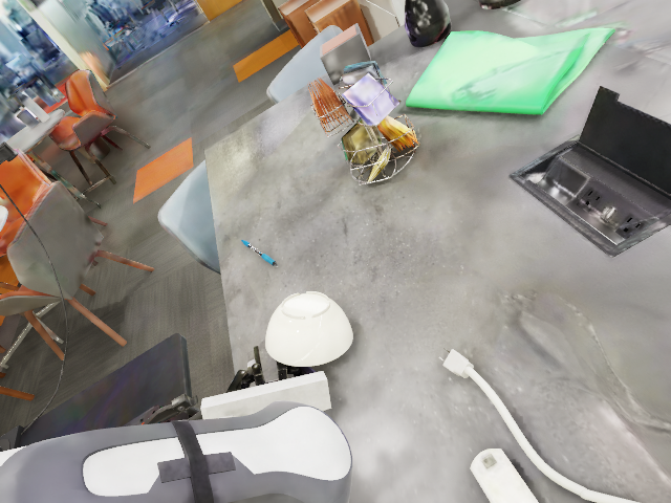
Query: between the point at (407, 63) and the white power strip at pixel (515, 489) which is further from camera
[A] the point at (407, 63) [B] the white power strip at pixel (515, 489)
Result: A
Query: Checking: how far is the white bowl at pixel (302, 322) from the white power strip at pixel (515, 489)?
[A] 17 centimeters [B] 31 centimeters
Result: B
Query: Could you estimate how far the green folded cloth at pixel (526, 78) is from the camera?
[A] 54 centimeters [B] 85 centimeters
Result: B
